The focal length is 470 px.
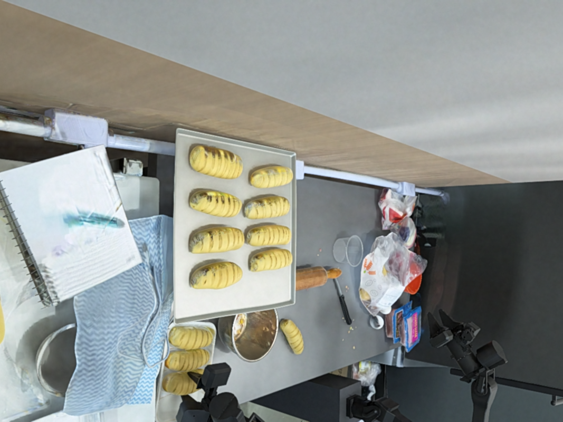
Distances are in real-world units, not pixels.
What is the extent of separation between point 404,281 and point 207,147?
1.050 metres

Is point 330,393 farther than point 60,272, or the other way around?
point 330,393

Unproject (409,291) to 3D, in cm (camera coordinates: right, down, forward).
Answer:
(51.0, 32.0, 187.7)

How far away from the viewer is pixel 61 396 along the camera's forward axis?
2.580 ft

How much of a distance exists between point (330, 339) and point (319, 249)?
1.004 feet

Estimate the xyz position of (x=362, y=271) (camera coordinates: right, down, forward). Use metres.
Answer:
(0.282, 0.211, 1.648)

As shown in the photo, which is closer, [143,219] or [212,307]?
[143,219]

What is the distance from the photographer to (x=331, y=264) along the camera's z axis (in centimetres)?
158.1

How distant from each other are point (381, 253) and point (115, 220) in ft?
3.682

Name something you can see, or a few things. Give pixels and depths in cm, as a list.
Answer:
- pastry (193,357): 108.1 cm
- spiral notebook (60,213): 70.2 cm
- cord (150,324): 87.5 cm
- clear plastic cup (346,252): 154.0 cm

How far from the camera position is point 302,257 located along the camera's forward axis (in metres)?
1.461

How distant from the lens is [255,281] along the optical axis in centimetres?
108.8

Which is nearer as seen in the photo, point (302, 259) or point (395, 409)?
point (302, 259)

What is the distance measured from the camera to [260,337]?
1.244m

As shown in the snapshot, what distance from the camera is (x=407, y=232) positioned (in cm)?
179.9

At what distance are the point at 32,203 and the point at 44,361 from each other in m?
0.312

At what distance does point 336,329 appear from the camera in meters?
1.598

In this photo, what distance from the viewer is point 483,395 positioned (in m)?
1.345
